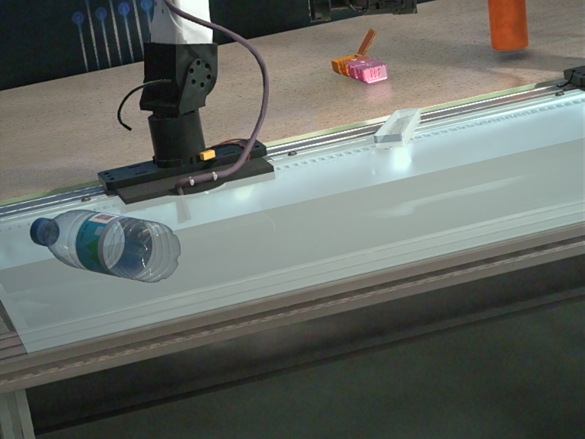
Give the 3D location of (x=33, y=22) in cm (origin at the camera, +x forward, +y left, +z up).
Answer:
(322.5, 40.3, 30.6)

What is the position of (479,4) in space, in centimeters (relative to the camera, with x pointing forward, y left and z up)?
(327.3, -29.5, 33.9)

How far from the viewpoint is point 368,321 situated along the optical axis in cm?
213.9

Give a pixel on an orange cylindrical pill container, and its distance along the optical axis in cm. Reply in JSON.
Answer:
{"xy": [512, 34], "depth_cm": 282.5}

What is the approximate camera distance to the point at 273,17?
10.912 feet

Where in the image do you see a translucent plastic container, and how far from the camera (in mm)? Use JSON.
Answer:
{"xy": [386, 137], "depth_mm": 2467}

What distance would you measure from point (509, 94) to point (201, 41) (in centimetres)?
42.8

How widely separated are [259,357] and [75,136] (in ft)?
2.689

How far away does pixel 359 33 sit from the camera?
3201 mm

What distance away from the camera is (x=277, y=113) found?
9.029 ft

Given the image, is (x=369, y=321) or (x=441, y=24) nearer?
(x=369, y=321)

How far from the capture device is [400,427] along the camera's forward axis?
12.023ft

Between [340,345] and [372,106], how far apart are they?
0.685 meters

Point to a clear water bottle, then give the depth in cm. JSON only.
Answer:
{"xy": [129, 242], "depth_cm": 206.7}

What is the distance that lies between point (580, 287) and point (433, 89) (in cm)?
66.5

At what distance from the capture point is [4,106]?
309.3 centimetres

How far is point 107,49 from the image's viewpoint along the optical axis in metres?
3.265

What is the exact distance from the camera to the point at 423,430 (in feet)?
11.932

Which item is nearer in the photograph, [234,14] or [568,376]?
[234,14]
